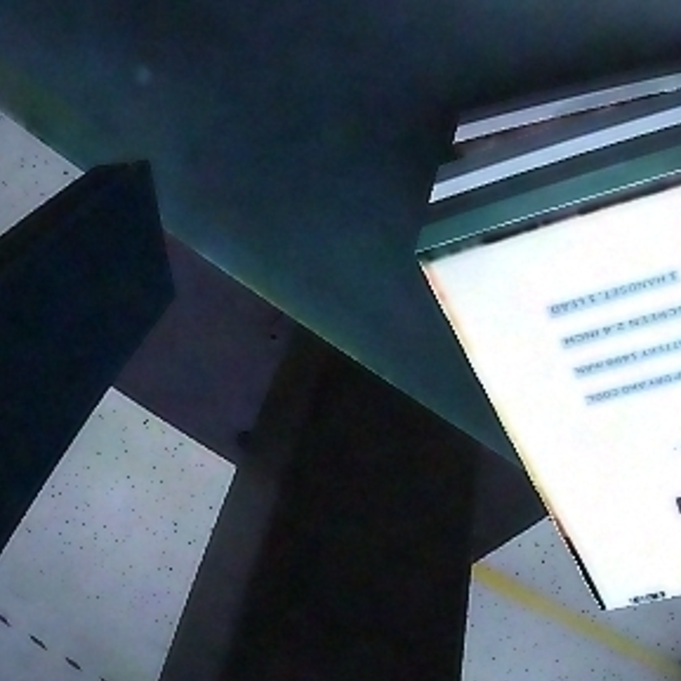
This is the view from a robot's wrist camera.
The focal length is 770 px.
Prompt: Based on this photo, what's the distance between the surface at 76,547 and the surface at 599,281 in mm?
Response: 1675 mm

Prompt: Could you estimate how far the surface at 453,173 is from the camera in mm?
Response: 201 mm

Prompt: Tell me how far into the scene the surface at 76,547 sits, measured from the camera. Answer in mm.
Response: 1629 mm

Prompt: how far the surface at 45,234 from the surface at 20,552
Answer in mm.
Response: 1876 mm

